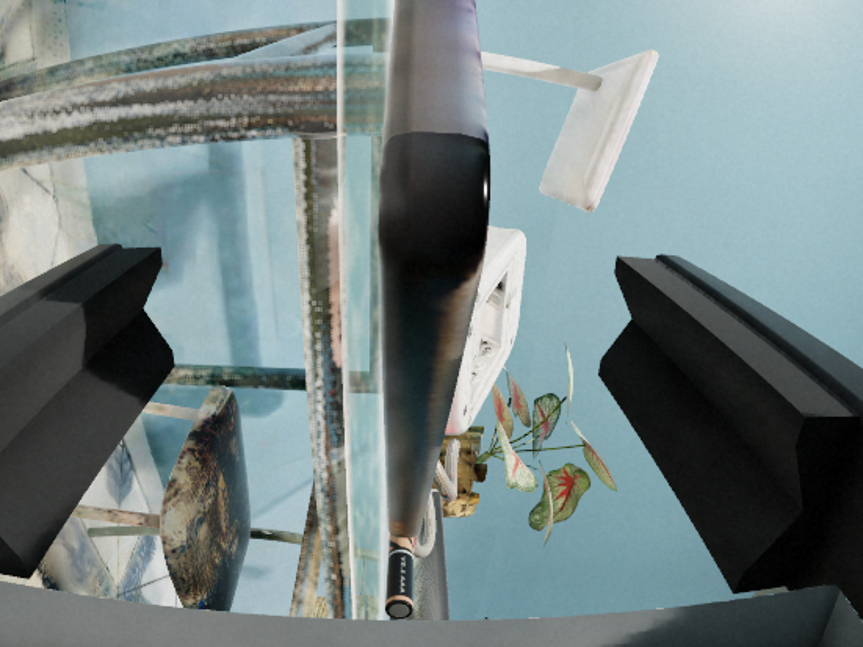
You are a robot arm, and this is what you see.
gripper tip distance to the copper top battery at pixel x=397, y=555 (m):
0.149
Cam view up-or-down from the tool axis for point x=137, y=138:
up
fingertip plane to point x=137, y=138 (m):
0.200
point x=137, y=138 lateral side relative to the gripper:
left
TCP lateral offset to point x=129, y=137 (m):
0.137 to the left
point x=129, y=137 depth along approach from the gripper tips (m):
0.199
Gripper-view vertical move to point x=129, y=137:
up
